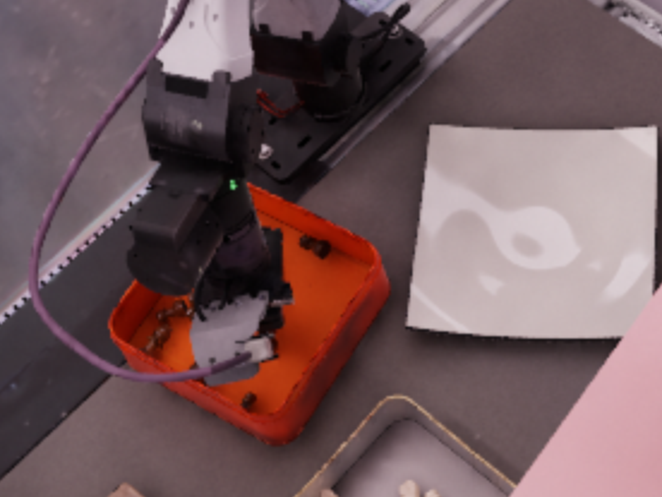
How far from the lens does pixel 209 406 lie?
1.30 metres

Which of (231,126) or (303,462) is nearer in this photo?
(231,126)

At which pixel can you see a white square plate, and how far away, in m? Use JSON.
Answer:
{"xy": [524, 253], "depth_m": 1.325}

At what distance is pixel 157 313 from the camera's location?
1.36 m

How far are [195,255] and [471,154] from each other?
1.157 ft

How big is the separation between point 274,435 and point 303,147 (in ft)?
0.93

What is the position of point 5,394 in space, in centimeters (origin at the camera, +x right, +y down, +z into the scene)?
(-28.9, 13.0, 135.9)

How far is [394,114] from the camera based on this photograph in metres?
1.43

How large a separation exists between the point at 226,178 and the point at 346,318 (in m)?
0.20

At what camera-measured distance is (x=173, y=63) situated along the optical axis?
3.628 ft

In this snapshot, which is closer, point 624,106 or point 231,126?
point 231,126

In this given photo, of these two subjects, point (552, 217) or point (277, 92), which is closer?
point (552, 217)

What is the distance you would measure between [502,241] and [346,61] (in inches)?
8.37

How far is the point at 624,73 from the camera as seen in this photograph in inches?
55.25

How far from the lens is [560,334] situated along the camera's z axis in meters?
1.27

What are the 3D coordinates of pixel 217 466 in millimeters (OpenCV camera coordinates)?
(-97, 186, 1292)

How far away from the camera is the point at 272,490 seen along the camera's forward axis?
1272 mm

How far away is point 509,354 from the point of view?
4.232 feet
